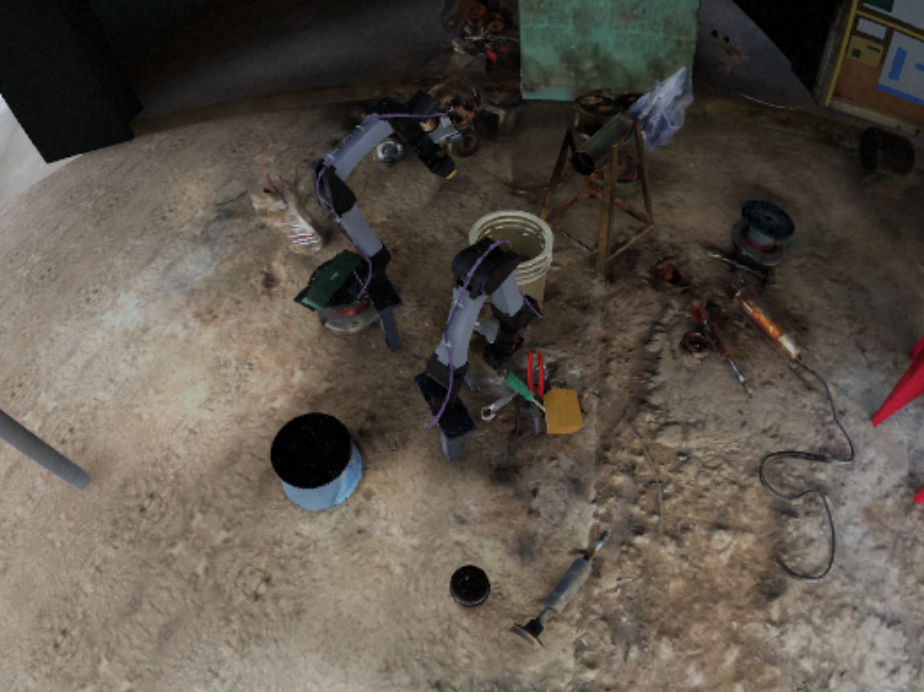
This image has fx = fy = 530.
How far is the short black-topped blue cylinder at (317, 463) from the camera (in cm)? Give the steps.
Actual span: about 28.8 cm
Edge pixels: (294, 417), (338, 504)
Span in the image = sqrt((338 - 294)^2 + (504 - 417)^2) = 97 px
Depth = focal length * actual span / span in the image = 530 * 28.8 / 97 = 157.4 cm
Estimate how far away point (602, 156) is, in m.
1.525
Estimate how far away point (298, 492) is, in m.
1.596
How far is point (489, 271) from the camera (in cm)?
101.3
